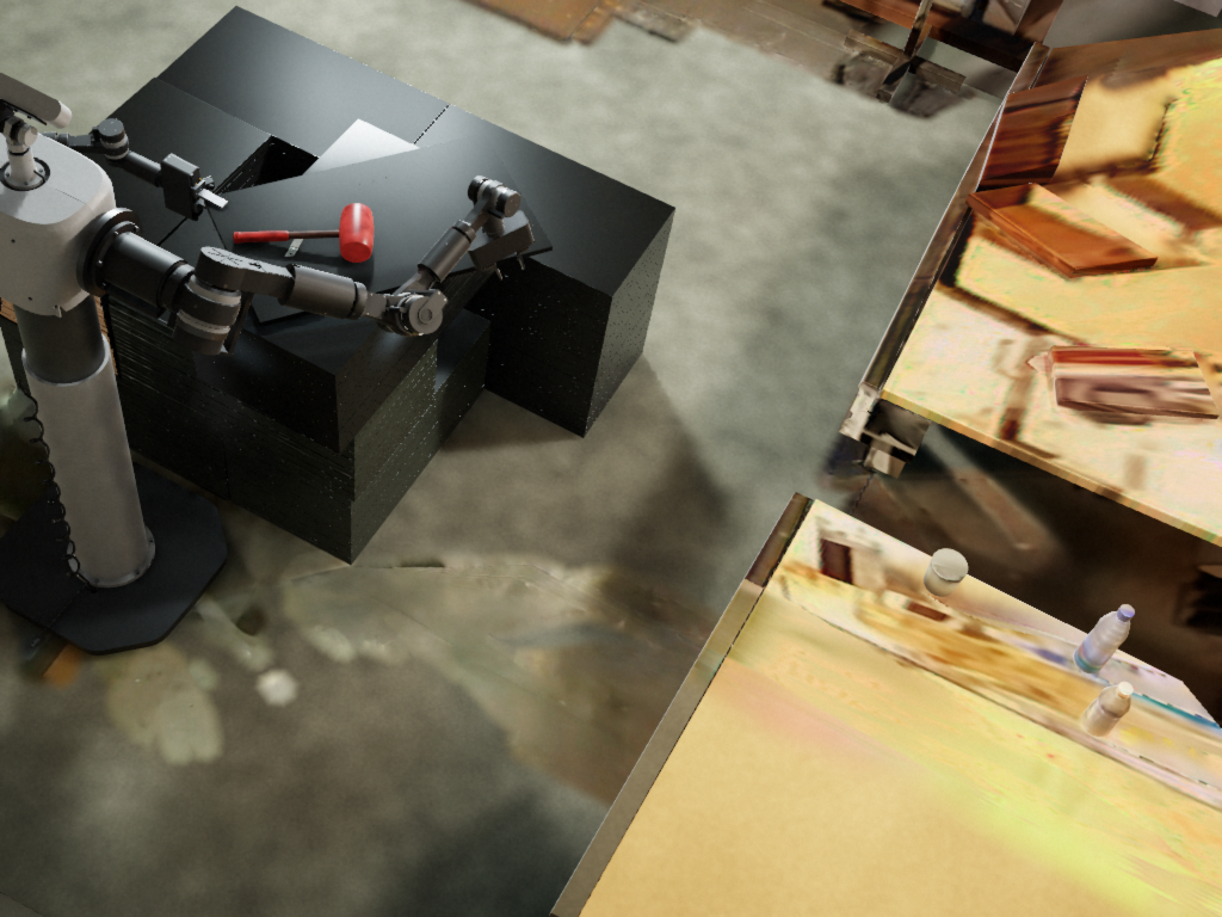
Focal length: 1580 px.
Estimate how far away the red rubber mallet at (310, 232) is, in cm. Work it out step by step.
Physical size: about 30.9 cm
Edge pixels: (233, 232), (373, 232)
Apparent size = 373 - 233 = 140 px
Distance = focal length * physical size / apparent size = 1580 * 30.9 / 140 = 348.7 cm
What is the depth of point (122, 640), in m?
3.857
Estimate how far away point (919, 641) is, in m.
3.297
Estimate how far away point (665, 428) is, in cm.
450.5
